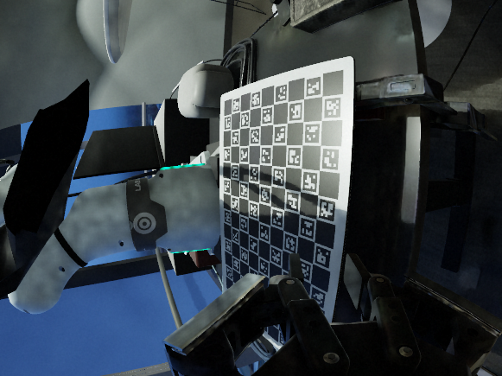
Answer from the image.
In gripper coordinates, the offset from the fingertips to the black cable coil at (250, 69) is 78 mm to the left, 218 mm up and 271 mm forward.
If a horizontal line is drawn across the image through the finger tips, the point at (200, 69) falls above it.
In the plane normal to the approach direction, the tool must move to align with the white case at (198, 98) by 172 mm to the left and 174 mm up.
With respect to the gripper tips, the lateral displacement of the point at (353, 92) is 24 mm to the right.
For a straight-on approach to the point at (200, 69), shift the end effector 170 mm to the left and 233 mm up.
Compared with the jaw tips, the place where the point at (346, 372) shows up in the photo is lower.
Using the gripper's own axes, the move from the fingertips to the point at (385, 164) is 62 mm to the right, 68 mm up and 53 mm forward.
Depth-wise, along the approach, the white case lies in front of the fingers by 285 mm.
